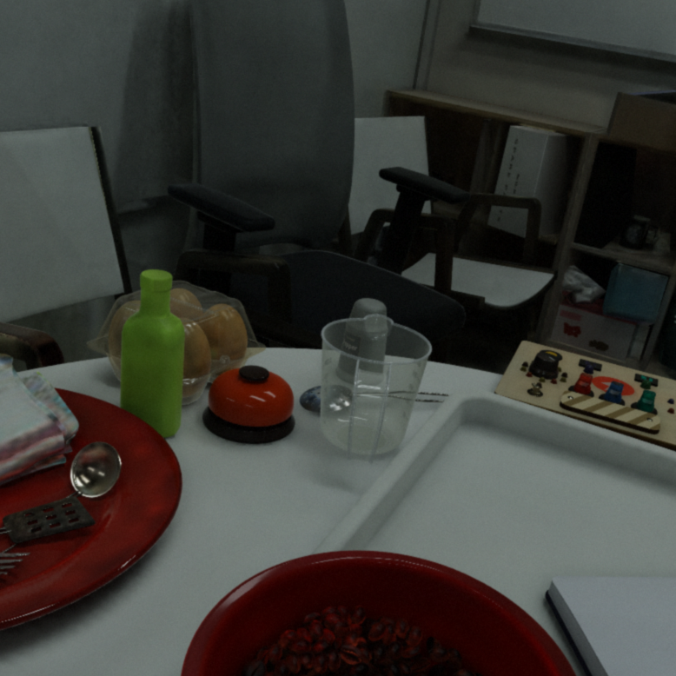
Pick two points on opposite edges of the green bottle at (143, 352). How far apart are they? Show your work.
True size ≈ 4.2 cm
Edges: (121, 351), (184, 354)
Size in the image = √((184 - 121)² + (354 - 351)²) = 63 px
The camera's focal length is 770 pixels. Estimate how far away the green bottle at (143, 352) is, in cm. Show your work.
Depth = focal length × true size / size in the image = 770 × 4.2 / 63 = 51.3 cm
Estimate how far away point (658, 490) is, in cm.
59.8
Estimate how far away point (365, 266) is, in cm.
188.3
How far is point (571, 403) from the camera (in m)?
0.652
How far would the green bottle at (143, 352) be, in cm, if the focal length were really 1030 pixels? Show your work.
Depth = focal length × true size / size in the image = 1030 × 4.2 / 63 = 68.7 cm
